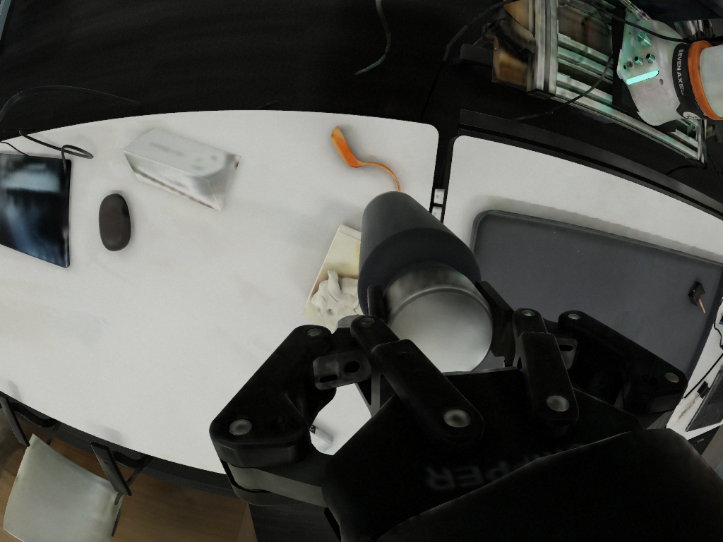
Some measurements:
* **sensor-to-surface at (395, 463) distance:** 62 millimetres
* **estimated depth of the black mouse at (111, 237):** 451 millimetres
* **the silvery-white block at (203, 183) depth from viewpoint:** 434 millimetres
